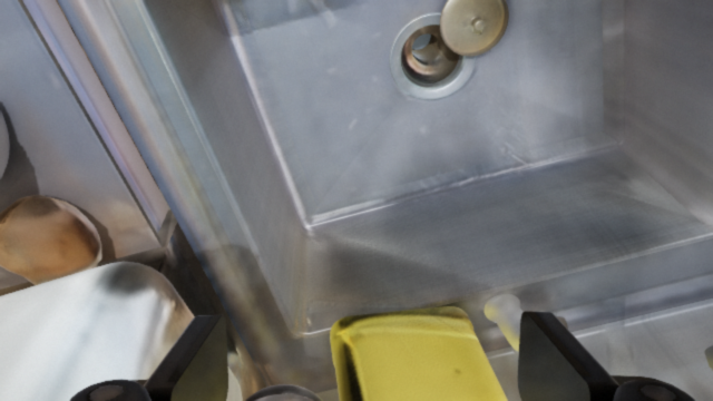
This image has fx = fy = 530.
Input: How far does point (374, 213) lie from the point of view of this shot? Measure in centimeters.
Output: That's 77.0 cm.
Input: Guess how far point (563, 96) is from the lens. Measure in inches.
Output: It's roughly 28.1 in from the lens.
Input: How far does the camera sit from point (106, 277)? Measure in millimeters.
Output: The depth is 273 mm.
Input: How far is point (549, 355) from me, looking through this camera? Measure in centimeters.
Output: It's about 10.8 cm away.
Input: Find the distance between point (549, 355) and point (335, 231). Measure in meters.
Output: 0.655 m or so.
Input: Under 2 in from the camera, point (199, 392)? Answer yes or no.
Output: no
